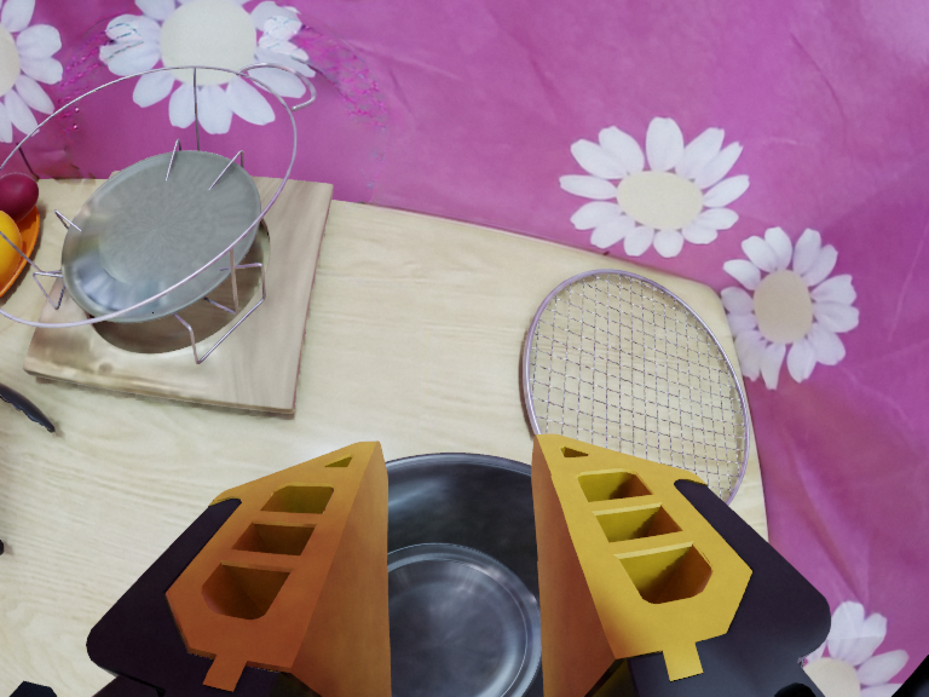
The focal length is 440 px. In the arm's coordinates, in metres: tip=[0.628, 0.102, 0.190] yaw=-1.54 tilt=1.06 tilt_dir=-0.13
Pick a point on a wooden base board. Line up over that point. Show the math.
Wooden base board: pixel (261, 385)
Where the gripper would land: (384, 512)
Offset right in the image: about -0.081 m
Offset up in the image: about 0.080 m
Image right, in the arm's axes = (cos(yaw), sin(yaw)) = (cos(-1.54), sin(-1.54)) = (0.031, -1.000)
Image up, in the arm's axes = (-sin(yaw), cos(yaw)) = (1.000, 0.031)
Move = offset right * image right + offset up * image up = -0.081 * (0.031, -1.000) + 0.080 * (1.000, 0.031) = (0.077, 0.083) m
Target = tip + move = (0.628, 0.102) + (0.077, 0.083) = (0.705, 0.185) m
Distance to move = sqrt(0.077^2 + 0.083^2) = 0.113 m
Lined up before the move (within 0.02 m)? 0.113 >= 0.02, so no
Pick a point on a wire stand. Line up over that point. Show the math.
Wire stand: pixel (138, 305)
Where the gripper would land: (384, 512)
Offset right in the image: about -0.126 m
Offset up in the image: about 0.071 m
Image right, in the arm's axes = (cos(yaw), sin(yaw)) = (cos(-1.54), sin(-1.54)) = (0.031, -1.000)
Image up, in the arm's axes = (-sin(yaw), cos(yaw)) = (1.000, 0.031)
Move = offset right * image right + offset up * image up = -0.126 * (0.031, -1.000) + 0.071 * (1.000, 0.031) = (0.067, 0.128) m
Target = tip + move = (0.628, 0.102) + (0.067, 0.128) = (0.695, 0.230) m
Distance to move = sqrt(0.067^2 + 0.128^2) = 0.144 m
Lined up before the move (within 0.02 m)? 0.144 >= 0.02, so no
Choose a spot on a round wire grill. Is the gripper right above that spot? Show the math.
Round wire grill: pixel (528, 345)
Where the gripper would land: (384, 512)
Offset right in the image: about 0.115 m
Offset up in the image: about 0.135 m
Image right, in the arm's axes = (cos(yaw), sin(yaw)) = (cos(-1.54), sin(-1.54)) = (0.031, -1.000)
Image up, in the arm's axes = (-sin(yaw), cos(yaw)) = (1.000, 0.031)
Move = offset right * image right + offset up * image up = 0.115 * (0.031, -1.000) + 0.135 * (1.000, 0.031) = (0.139, -0.111) m
Target = tip + move = (0.628, 0.102) + (0.139, -0.111) = (0.767, -0.009) m
Distance to move = sqrt(0.139^2 + (-0.111)^2) = 0.178 m
Lined up (within 0.02 m)? 0.178 >= 0.02, so no
